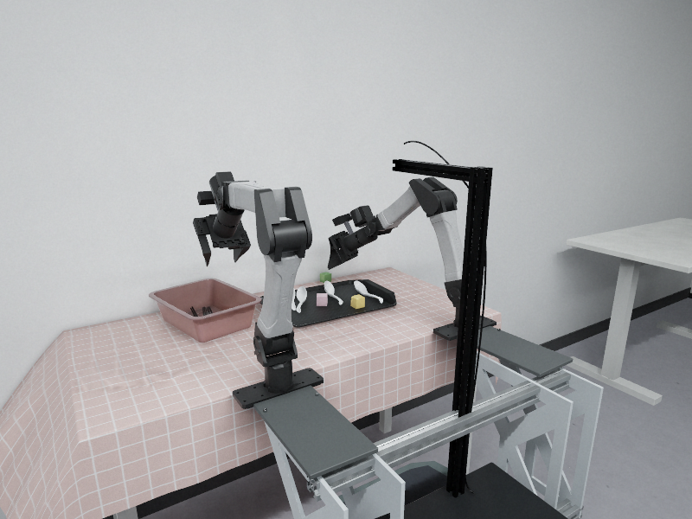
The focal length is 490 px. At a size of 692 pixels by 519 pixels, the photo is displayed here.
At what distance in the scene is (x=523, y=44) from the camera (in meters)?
2.168

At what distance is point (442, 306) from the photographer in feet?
5.253

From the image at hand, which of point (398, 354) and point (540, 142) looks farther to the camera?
point (540, 142)

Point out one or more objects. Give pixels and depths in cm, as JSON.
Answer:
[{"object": "pink box", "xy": [237, 310], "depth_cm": 137.5}, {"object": "pink tablecloth", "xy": [126, 449], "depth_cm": 98.4}]

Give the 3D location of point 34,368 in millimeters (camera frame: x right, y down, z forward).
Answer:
(-880, 310, 1389)

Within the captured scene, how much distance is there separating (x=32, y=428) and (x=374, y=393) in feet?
2.736

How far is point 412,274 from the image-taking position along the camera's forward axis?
6.971ft

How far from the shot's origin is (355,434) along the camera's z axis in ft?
3.013

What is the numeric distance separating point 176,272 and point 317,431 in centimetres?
85.1

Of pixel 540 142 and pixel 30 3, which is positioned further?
pixel 540 142

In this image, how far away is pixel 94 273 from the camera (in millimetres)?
1440

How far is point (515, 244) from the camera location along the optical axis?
2.463 meters

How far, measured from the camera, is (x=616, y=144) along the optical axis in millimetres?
2745

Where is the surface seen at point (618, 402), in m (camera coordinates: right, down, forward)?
(1.347, 0.708, 2.351)

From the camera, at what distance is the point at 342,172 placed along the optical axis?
181.4cm

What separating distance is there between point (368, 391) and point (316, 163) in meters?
0.841

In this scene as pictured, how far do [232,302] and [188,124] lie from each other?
55.4 cm

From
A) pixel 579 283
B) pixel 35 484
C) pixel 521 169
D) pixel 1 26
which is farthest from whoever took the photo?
pixel 579 283
